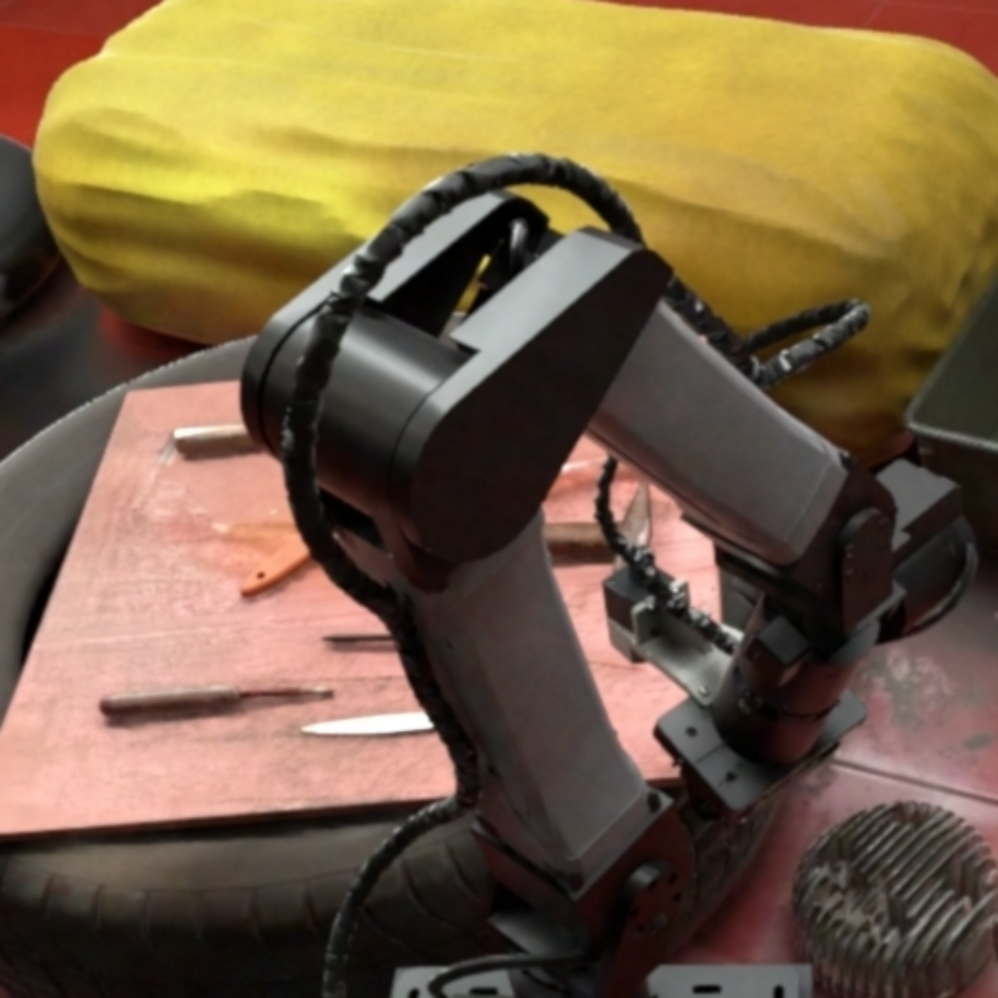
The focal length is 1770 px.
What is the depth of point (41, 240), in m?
1.830
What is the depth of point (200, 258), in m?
1.615
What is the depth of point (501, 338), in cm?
55.8
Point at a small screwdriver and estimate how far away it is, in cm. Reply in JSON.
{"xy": [108, 705], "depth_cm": 105.0}
